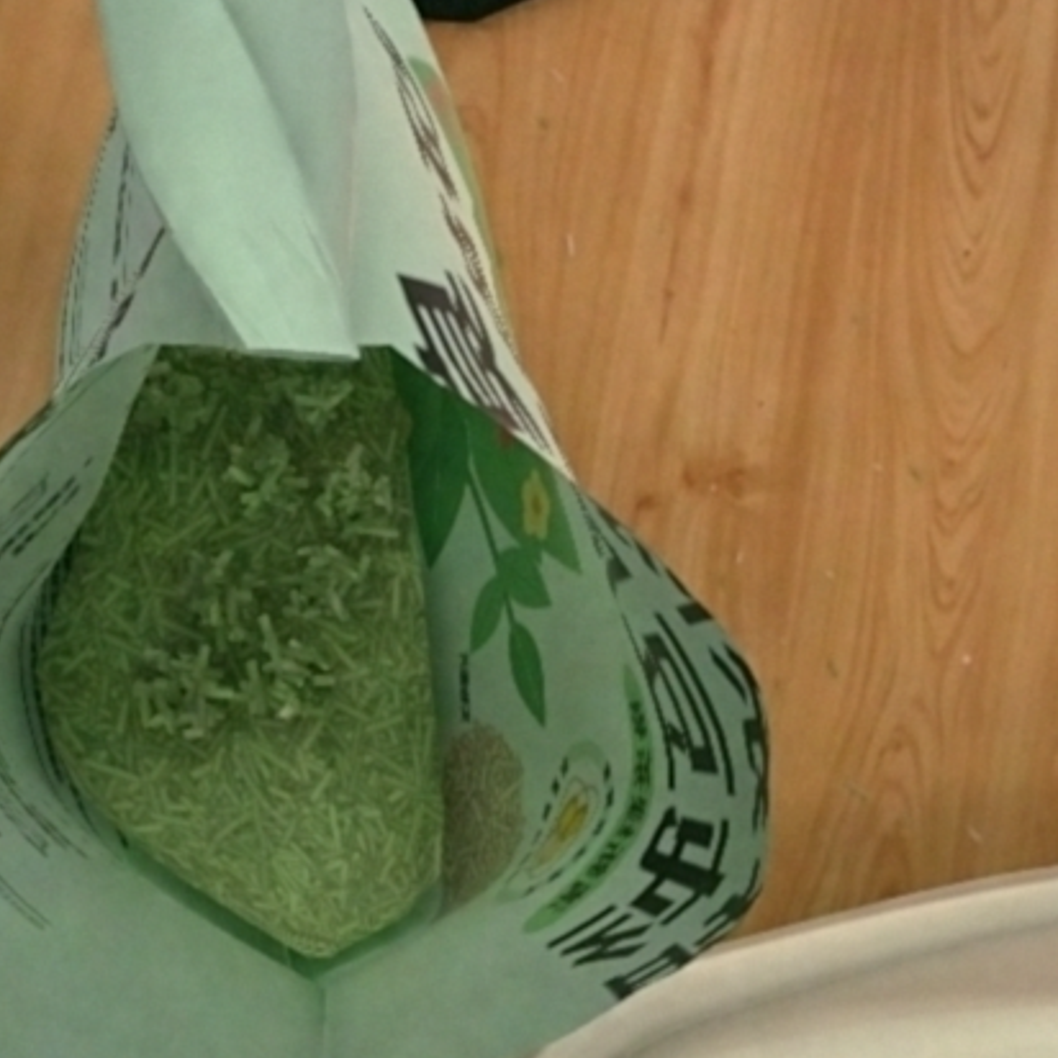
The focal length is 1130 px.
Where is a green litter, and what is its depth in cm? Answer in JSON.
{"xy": [196, 674], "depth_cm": 23.4}
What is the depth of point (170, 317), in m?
0.109
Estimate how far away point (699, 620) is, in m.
0.132
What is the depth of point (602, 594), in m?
0.183
